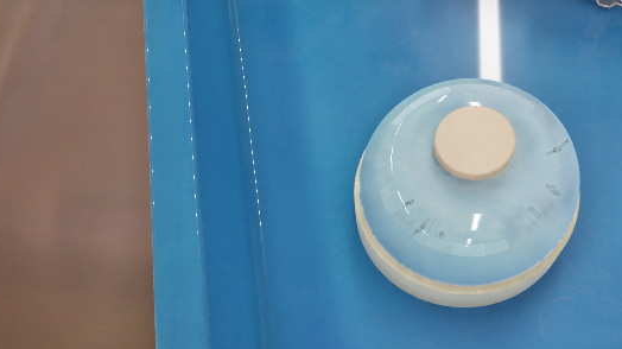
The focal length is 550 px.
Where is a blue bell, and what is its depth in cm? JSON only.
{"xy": [505, 188], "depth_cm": 13.8}
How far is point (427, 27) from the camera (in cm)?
20.3
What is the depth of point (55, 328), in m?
0.19
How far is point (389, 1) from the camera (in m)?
0.21
